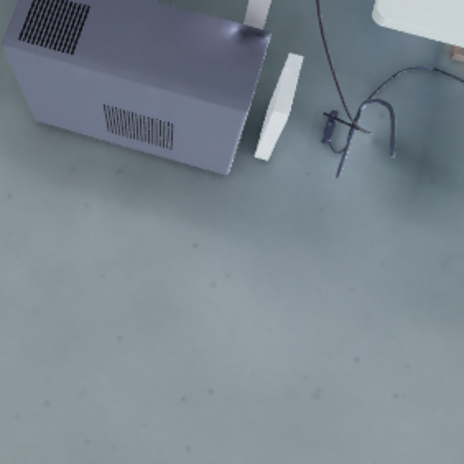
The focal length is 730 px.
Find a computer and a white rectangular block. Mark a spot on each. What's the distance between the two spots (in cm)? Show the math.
Computer: pixel (171, 56), depth ~ 140.6 cm
White rectangular block: pixel (287, 91), depth ~ 151.0 cm
Difference in the image plane ~ 24.9 cm
Depth difference = 151.0 - 140.6 = 10.4 cm
Total distance = sqrt(difference in the image plane**2 + depth difference**2) = sqrt(24.9**2 + 10.4**2) = 27.0 cm
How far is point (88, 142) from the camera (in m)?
1.807
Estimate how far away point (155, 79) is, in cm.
139.5
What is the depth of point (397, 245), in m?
1.725
